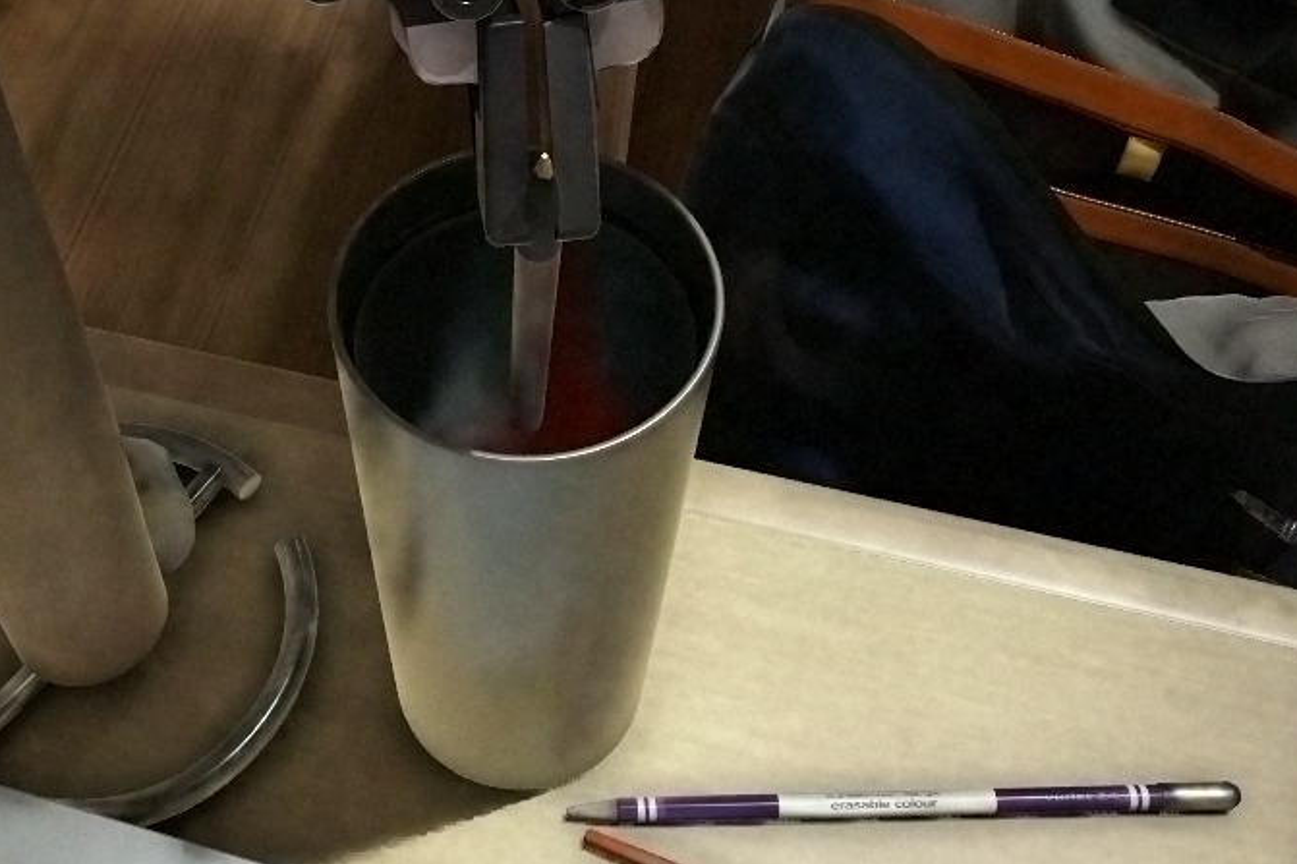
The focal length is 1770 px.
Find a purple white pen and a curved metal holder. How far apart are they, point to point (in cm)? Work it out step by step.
Purple white pen: at (876, 799), depth ≈ 49.0 cm
Curved metal holder: at (306, 611), depth ≈ 52.5 cm
Offset in the image plane ≈ 16.7 cm
Depth offset = 52.5 − 49.0 = 3.5 cm
Straight-line distance = √(offset in the image plane² + depth offset²) = √(16.7² + 3.5²) = 17.1 cm
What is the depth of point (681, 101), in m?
1.639
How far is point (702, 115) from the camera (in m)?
1.630
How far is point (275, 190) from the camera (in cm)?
161.0
